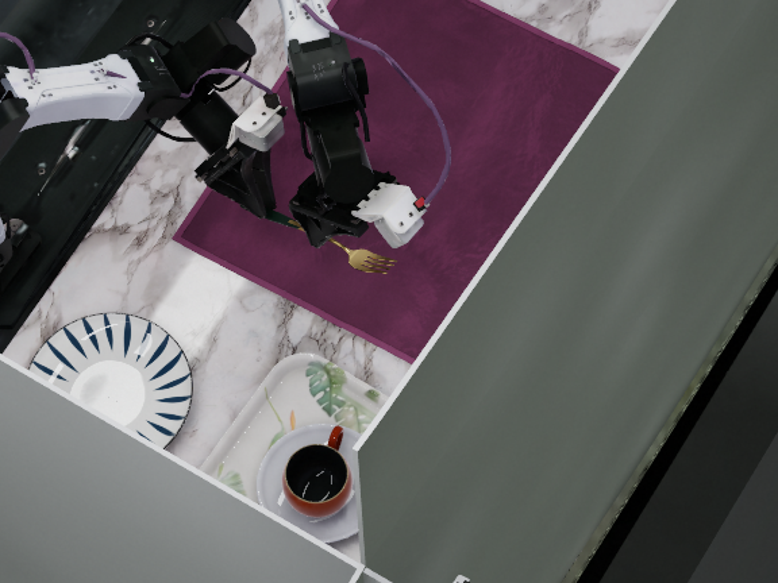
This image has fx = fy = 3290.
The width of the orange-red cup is 0.08 m.
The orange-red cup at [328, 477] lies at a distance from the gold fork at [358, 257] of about 0.26 m.
